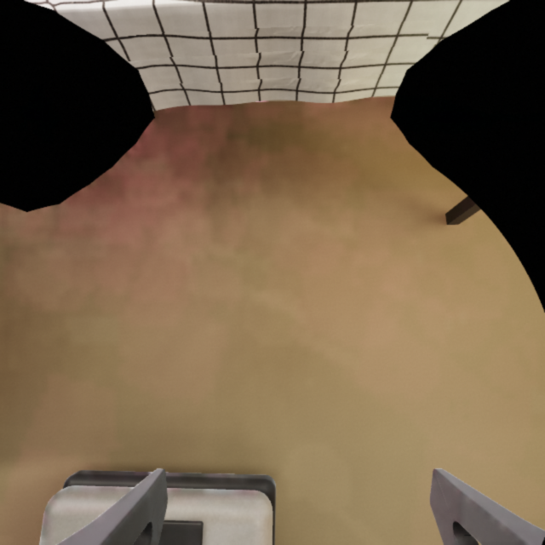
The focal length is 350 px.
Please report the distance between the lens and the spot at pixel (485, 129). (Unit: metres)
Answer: 0.016 metres
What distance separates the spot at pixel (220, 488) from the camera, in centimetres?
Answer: 79.3 centimetres
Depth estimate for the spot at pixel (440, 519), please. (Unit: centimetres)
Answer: 11.2 centimetres
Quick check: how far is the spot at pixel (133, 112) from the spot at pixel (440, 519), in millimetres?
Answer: 142 millimetres
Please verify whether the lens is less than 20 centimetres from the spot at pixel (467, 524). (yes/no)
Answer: yes
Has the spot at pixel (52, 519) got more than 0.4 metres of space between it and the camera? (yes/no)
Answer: yes
